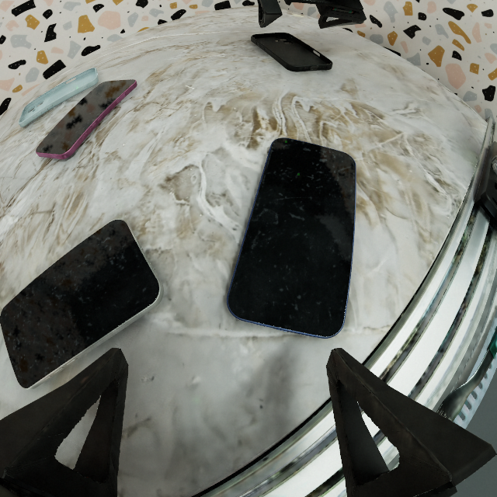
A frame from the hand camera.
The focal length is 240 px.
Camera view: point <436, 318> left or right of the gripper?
right
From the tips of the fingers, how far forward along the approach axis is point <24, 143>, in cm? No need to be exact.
21
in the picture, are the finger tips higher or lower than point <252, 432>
higher
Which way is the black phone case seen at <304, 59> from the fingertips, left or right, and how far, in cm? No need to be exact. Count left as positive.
-11
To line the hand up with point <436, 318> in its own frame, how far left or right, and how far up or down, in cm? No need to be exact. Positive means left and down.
-15, 2
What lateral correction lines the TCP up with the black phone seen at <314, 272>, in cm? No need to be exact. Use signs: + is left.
-5
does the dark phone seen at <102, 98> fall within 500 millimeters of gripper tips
yes
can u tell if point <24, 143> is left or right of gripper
left
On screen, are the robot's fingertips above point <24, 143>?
no
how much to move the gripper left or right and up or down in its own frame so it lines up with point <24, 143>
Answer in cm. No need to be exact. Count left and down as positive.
30, -12
